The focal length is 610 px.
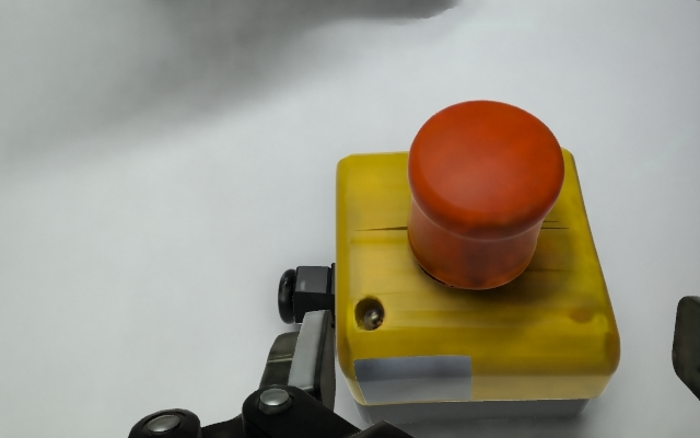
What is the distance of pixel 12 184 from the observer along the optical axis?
267 mm

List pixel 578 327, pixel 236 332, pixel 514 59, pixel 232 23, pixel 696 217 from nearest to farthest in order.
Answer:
pixel 578 327
pixel 236 332
pixel 696 217
pixel 514 59
pixel 232 23

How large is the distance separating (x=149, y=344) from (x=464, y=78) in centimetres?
18.5

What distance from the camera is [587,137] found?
0.271 m

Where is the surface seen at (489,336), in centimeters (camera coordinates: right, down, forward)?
(3.7, 3.1, 16.3)

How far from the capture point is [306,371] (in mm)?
120

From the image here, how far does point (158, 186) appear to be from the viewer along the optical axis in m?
0.264

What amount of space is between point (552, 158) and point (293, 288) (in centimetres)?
10.2

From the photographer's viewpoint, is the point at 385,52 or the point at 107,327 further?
the point at 385,52

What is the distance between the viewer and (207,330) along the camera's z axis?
22.9cm

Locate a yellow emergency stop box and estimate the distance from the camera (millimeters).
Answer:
(514, 302), 165 millimeters

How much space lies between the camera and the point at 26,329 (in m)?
0.231

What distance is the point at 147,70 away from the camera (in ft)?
0.991

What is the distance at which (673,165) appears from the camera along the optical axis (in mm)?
262

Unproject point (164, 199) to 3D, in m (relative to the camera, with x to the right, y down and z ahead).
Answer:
(-0.079, -0.008, 0.261)

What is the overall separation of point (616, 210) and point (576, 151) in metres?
0.033

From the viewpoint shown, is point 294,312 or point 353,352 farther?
point 294,312

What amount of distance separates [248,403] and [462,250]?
64 mm
